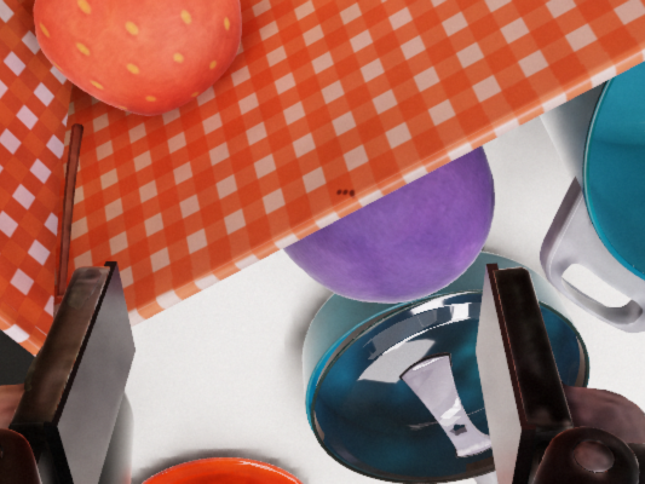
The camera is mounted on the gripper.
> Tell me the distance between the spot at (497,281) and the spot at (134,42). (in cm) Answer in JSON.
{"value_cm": 10.8}
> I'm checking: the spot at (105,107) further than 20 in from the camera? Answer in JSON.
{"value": false}
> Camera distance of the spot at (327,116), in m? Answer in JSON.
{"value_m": 0.193}
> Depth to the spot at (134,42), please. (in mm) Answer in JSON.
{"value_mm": 198}
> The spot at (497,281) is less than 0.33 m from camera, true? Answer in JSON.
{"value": true}
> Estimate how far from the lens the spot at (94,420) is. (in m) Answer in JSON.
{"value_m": 0.131}
